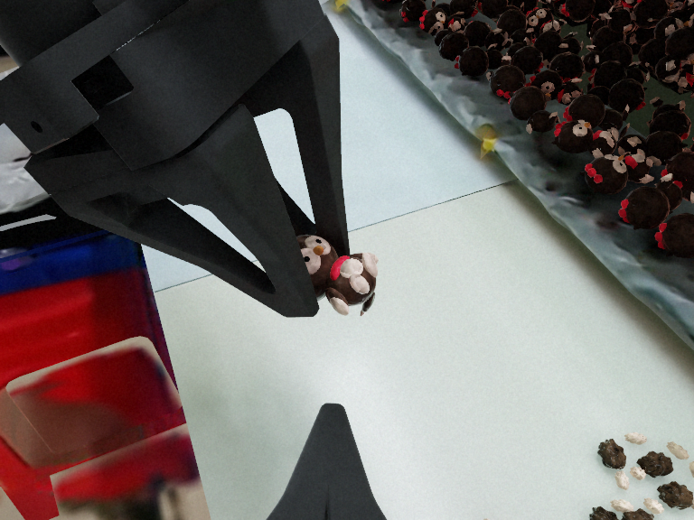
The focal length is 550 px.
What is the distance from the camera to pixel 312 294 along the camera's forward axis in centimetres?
17.2

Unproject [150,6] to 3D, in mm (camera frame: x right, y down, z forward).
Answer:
(-39, -50, 109)

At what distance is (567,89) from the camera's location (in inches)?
14.49

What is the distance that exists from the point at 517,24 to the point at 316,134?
1.112 feet

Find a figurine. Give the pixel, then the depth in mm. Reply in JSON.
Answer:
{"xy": [498, 78], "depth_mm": 372}

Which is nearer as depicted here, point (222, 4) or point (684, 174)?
point (222, 4)

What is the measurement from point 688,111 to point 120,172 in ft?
1.314

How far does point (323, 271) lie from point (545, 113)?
0.784 feet

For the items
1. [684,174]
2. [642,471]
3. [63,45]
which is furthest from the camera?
[684,174]

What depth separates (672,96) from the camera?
15.79 inches

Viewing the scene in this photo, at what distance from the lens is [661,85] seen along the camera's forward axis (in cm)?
41.1

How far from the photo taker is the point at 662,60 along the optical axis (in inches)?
14.64

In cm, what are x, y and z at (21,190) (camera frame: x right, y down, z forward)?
(-31.4, -6.7, 52.9)

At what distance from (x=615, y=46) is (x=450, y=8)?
135mm

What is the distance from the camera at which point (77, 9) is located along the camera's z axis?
0.114 m

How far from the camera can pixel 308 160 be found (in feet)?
0.551

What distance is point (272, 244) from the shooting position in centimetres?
14.6

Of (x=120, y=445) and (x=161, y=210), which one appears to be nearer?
(x=161, y=210)
